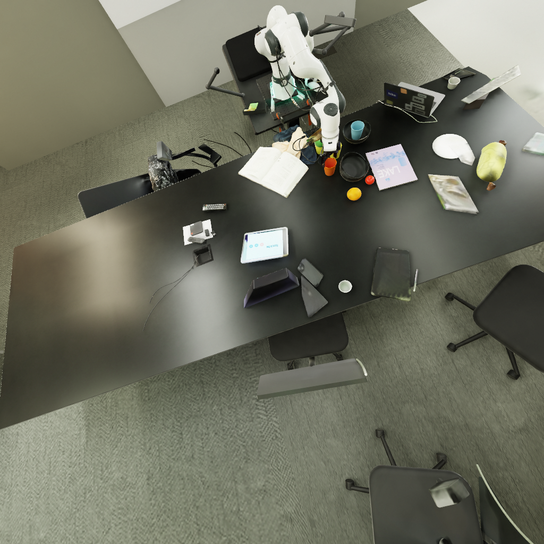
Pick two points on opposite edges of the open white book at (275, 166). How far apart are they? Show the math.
Real size ≈ 24.9 cm
Edge pixels: (265, 186), (282, 153)
Size in pixels = √((282 − 265)² + (186 − 153)²) = 37 px
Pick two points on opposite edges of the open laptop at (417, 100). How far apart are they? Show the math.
Real size ≈ 35.7 cm
Edge pixels: (384, 90), (437, 106)
Size in pixels = √((437 − 384)² + (106 − 90)²) = 55 px
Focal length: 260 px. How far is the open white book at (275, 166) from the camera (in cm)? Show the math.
Depth = focal length × real size ÷ size in pixels = 260 × 24.9 ÷ 37 = 175.0 cm
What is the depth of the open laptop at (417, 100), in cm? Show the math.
Depth = focal length × real size ÷ size in pixels = 260 × 35.7 ÷ 55 = 168.8 cm
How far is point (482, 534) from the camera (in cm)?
116.4
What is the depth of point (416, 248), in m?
1.351
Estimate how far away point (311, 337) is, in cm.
155.4
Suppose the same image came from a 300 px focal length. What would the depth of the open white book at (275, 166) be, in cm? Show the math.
Depth = focal length × real size ÷ size in pixels = 300 × 24.9 ÷ 37 = 201.9 cm
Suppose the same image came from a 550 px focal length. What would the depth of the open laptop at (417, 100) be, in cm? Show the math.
Depth = focal length × real size ÷ size in pixels = 550 × 35.7 ÷ 55 = 357.0 cm
